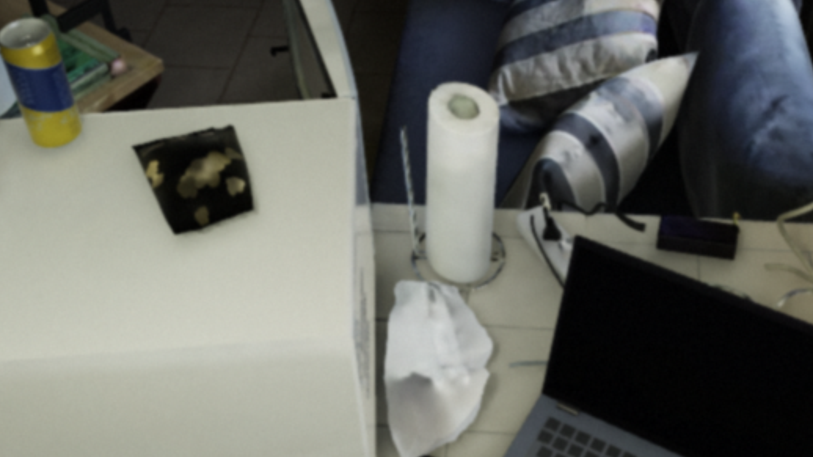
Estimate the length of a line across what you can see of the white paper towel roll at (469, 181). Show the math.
True size ≈ 8.7 cm
Opposite edges: (427, 180), (495, 183)
Size in pixels = √((495 − 427)² + (183 − 180)²) = 68 px
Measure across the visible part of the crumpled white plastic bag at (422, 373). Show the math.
True size ≈ 12.4 cm
Opposite edges: (384, 370), (486, 379)
Size in pixels = √((486 − 384)² + (379 − 370)²) = 102 px
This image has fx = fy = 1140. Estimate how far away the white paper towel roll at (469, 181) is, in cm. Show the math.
Distance from the camera = focal length × true size ÷ size in pixels = 1140 × 8.7 ÷ 68 = 145.9 cm
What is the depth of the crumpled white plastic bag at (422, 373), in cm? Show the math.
Distance from the camera = focal length × true size ÷ size in pixels = 1140 × 12.4 ÷ 102 = 138.6 cm
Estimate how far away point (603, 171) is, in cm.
193.0
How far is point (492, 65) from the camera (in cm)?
266.1
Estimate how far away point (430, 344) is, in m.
1.384
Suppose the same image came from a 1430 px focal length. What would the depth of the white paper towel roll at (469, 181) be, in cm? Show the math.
Distance from the camera = focal length × true size ÷ size in pixels = 1430 × 8.7 ÷ 68 = 183.0 cm
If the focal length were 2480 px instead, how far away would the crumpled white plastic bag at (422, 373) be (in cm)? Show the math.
Distance from the camera = focal length × true size ÷ size in pixels = 2480 × 12.4 ÷ 102 = 301.5 cm
